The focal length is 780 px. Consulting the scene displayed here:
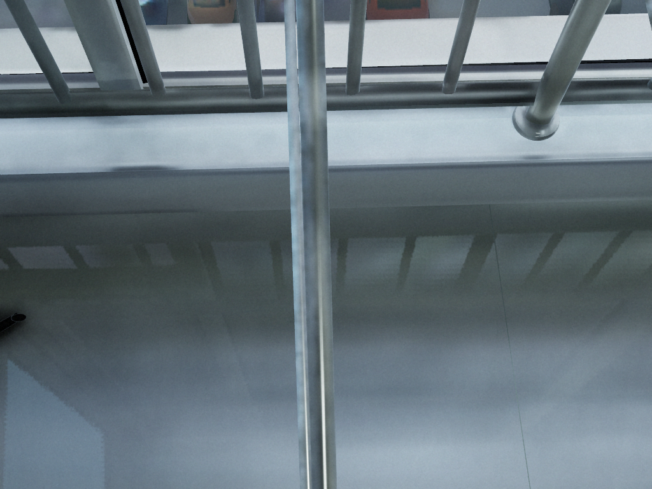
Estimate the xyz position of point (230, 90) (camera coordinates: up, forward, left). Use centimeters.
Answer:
(20.8, 104.8, 12.9)

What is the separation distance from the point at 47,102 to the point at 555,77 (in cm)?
68.1

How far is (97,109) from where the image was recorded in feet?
3.509

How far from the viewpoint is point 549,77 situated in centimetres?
103.3

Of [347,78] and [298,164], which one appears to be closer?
[298,164]

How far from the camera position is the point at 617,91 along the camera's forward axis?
3.543 feet

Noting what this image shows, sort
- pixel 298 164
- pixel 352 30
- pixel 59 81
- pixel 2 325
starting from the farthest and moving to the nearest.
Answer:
pixel 2 325
pixel 59 81
pixel 352 30
pixel 298 164

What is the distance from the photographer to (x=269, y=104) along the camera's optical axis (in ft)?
3.526

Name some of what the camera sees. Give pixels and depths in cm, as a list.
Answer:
- metal balcony railing (561, 69): 101.1 cm

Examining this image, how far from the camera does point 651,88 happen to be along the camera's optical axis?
1.062 m

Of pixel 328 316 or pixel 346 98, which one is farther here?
pixel 346 98

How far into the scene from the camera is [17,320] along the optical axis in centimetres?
110.8

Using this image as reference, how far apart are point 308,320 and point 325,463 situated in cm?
1.5

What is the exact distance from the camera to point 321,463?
82 mm

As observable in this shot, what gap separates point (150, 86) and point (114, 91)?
0.174 ft

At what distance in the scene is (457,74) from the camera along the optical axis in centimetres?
102.3

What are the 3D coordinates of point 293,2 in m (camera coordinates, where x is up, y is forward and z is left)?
(0.060, 0.193, 0.008)

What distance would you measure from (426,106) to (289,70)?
0.931 m
